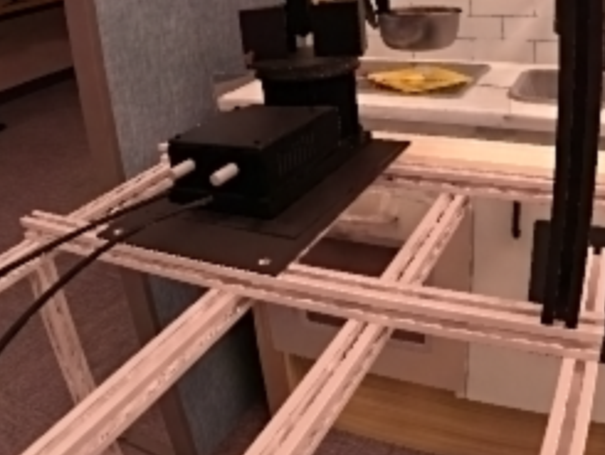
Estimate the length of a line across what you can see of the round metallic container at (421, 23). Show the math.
True size ≈ 10.4 cm
Opposite edges: (377, 28), (459, 28)
Size in the image = 459 - 377 = 82 px
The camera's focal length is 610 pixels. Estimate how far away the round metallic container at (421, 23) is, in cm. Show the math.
Distance = focal length * true size / size in the image = 610 * 10.4 / 82 = 77.4 cm
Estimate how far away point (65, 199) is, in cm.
225.8
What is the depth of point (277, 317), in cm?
95.2
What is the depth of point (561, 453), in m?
0.251
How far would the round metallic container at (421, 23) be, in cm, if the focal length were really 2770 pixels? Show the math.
Distance = focal length * true size / size in the image = 2770 * 10.4 / 82 = 351.3 cm
